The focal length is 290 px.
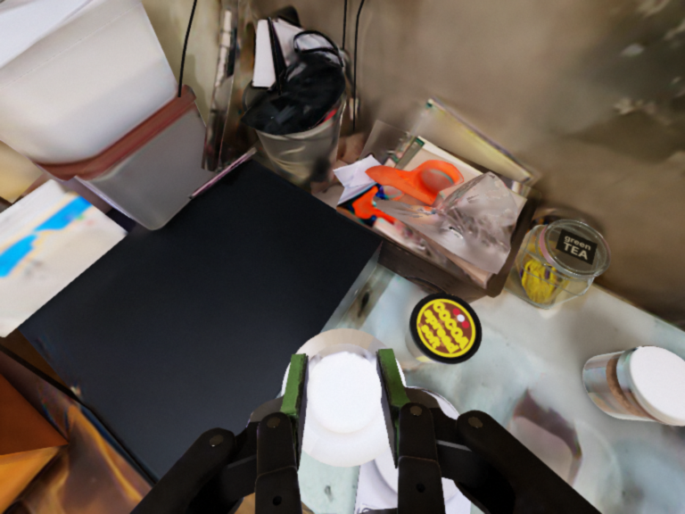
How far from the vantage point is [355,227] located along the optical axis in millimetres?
467

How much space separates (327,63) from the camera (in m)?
0.502

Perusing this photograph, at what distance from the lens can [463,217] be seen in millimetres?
414

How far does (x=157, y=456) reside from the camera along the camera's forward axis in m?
0.336

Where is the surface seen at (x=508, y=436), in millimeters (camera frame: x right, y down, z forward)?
(54, 58, 95)

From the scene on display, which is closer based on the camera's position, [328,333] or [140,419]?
[328,333]

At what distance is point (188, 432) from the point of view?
346mm

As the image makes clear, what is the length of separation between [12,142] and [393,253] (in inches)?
17.95

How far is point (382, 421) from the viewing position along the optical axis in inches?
5.97

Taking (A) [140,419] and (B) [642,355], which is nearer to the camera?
(A) [140,419]

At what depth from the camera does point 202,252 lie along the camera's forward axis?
1.470ft

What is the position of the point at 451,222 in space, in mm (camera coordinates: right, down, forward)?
(151, -47, 407)

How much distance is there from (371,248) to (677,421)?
44.3 cm

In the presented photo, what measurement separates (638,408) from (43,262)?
801 mm

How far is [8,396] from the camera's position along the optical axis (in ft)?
1.125

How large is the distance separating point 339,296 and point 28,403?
396 mm

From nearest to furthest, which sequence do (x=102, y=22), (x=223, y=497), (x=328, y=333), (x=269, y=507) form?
1. (x=269, y=507)
2. (x=223, y=497)
3. (x=328, y=333)
4. (x=102, y=22)
